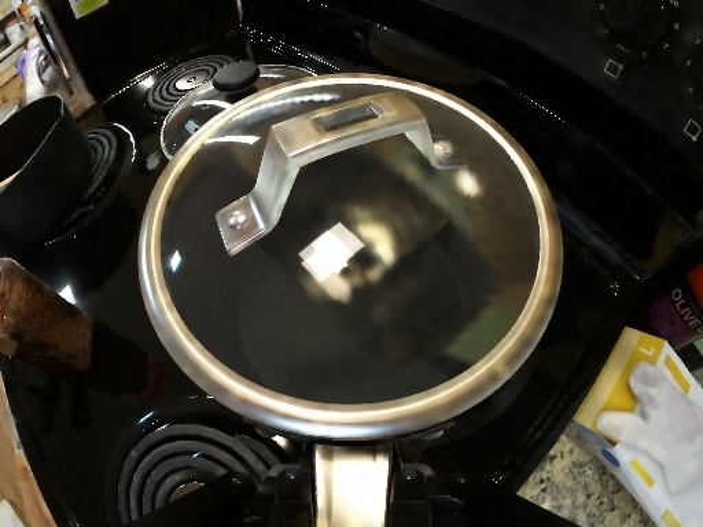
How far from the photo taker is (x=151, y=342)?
27.1cm

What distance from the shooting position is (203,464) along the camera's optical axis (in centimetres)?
21.3

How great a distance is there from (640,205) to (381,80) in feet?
0.853

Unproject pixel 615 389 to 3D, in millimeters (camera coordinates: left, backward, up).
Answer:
(-237, -246, -112)

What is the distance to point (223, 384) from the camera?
102mm

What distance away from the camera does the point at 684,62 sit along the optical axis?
0.453 feet

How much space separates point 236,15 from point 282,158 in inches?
28.32

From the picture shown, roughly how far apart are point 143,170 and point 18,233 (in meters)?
0.172

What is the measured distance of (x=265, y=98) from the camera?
0.168 m

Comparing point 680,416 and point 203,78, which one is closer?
point 680,416

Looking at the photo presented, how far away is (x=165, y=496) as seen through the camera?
0.200 metres

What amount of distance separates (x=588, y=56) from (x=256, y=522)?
33.1 centimetres

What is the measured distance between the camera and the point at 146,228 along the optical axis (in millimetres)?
130

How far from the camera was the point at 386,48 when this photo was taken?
1.223ft

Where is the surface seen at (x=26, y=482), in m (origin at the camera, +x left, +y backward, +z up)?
(1.368, -0.851, -0.922)

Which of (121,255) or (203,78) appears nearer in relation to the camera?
(121,255)

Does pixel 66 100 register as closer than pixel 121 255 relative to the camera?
No
